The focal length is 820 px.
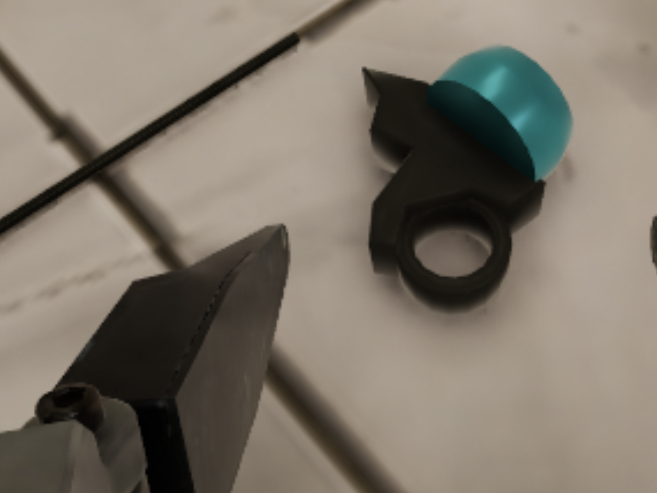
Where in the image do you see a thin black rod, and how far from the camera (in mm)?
(187, 104), 209 mm

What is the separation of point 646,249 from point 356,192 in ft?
0.226

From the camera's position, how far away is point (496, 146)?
0.172m

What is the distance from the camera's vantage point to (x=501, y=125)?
0.165m

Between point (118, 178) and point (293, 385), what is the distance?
0.069 metres

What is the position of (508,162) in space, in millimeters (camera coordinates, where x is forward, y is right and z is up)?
(173, 39, 18)

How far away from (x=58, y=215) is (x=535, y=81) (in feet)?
0.374

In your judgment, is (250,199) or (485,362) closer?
(485,362)

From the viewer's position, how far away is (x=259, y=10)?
0.739ft

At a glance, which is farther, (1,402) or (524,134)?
(1,402)

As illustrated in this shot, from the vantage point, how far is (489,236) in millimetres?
174

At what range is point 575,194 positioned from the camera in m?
0.186

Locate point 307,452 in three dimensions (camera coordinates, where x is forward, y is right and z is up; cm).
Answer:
(16.7, -0.4, -4.2)

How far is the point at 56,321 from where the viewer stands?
0.621 feet

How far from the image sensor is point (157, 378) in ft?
0.274

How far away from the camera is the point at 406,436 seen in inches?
6.52

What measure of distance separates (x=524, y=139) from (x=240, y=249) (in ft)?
0.235

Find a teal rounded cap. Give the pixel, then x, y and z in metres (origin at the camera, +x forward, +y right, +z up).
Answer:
[480, 141], at (0.176, 0.034, 0.023)
